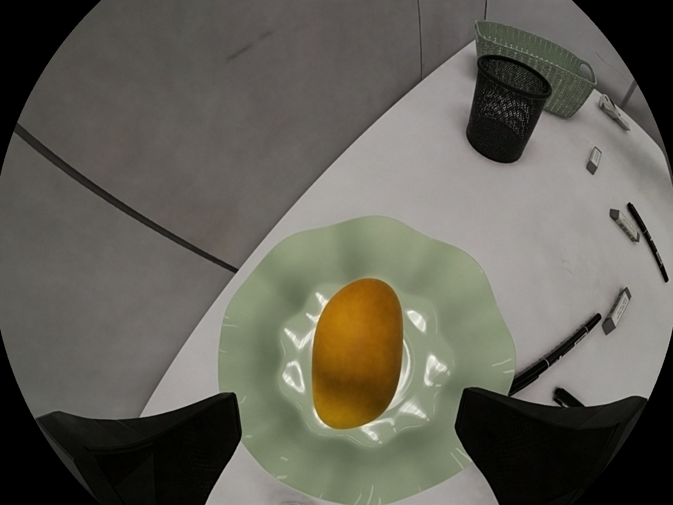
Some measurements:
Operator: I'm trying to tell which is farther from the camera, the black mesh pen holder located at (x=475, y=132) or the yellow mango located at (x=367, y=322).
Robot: black mesh pen holder
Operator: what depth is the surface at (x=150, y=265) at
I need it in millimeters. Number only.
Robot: 155
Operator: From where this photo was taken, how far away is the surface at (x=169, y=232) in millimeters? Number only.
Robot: 158
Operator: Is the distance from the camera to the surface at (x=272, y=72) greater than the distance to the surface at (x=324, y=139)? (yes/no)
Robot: No
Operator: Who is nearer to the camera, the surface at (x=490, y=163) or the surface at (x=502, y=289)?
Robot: surface at (x=502, y=289)
